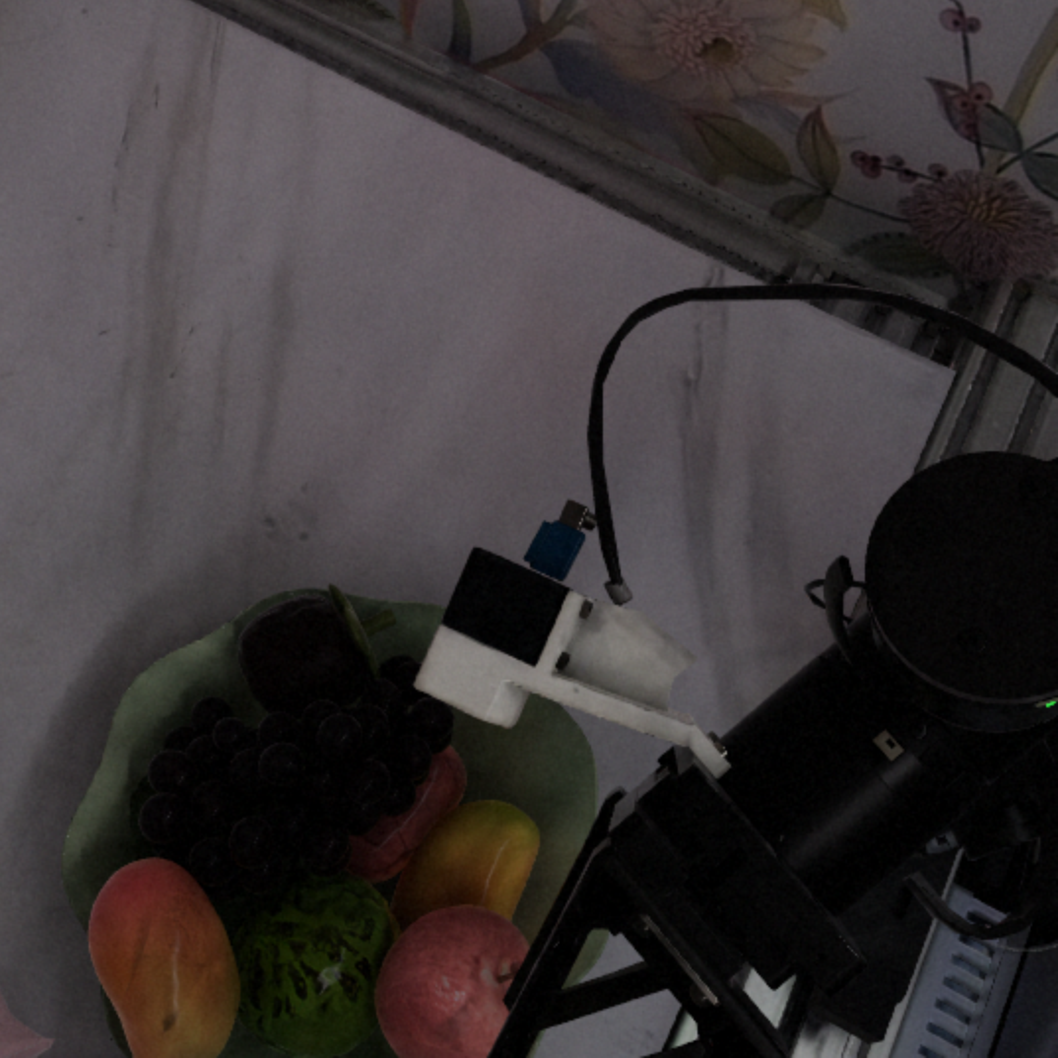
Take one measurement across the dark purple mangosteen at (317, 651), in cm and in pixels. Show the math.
Physical size ≈ 7.0 cm
Edges: (244, 679), (395, 623)
Apparent size = √((395 − 244)² + (679 − 623)²) = 161 px
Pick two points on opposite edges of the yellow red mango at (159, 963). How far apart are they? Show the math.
Physical size ≈ 4.9 cm
Edges: (100, 984), (228, 941)
Apparent size = √((228 − 100)² + (984 − 941)²) = 135 px
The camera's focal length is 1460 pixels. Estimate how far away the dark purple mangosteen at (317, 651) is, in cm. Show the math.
Depth = focal length × physical size ÷ apparent size = 1460 × 7.0 ÷ 161 = 63.5 cm
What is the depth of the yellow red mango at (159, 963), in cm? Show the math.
Depth = focal length × physical size ÷ apparent size = 1460 × 4.9 ÷ 135 = 53.0 cm
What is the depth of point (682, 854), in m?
0.373
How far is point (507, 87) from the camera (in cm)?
92.3
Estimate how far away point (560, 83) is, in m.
0.898
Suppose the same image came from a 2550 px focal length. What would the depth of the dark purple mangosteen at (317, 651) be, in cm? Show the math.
Depth = focal length × physical size ÷ apparent size = 2550 × 7.0 ÷ 161 = 110.9 cm
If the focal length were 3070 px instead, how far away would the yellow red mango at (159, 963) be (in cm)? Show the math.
Depth = focal length × physical size ÷ apparent size = 3070 × 4.9 ÷ 135 = 111.4 cm
